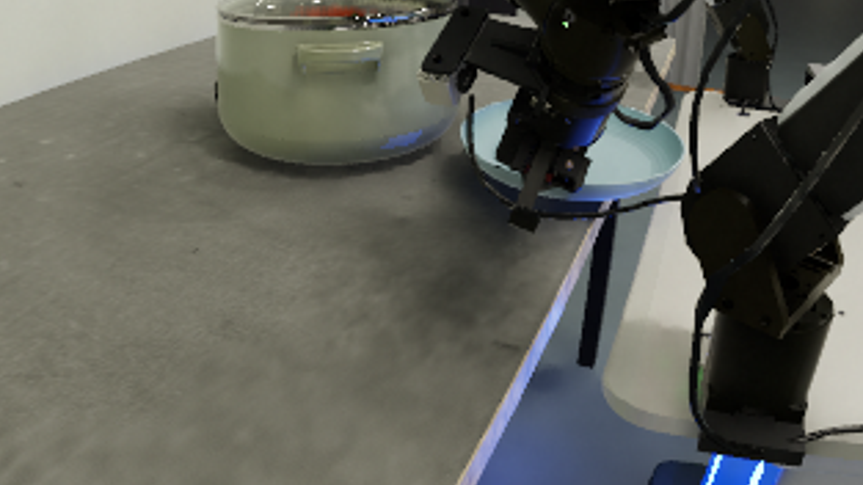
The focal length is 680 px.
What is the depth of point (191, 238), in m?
0.474
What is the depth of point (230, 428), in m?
0.299
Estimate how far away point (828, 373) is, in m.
0.341
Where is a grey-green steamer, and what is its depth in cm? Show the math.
Location: (271, 75)
Opposite edges: (335, 24), (341, 165)
Size in the image = √((341 − 335)² + (165 − 24)²) = 141 px
Physical size ≈ 12.3 cm
Depth = focal length × physical size ÷ size in the image = 680 × 12.3 ÷ 141 = 59.3 cm
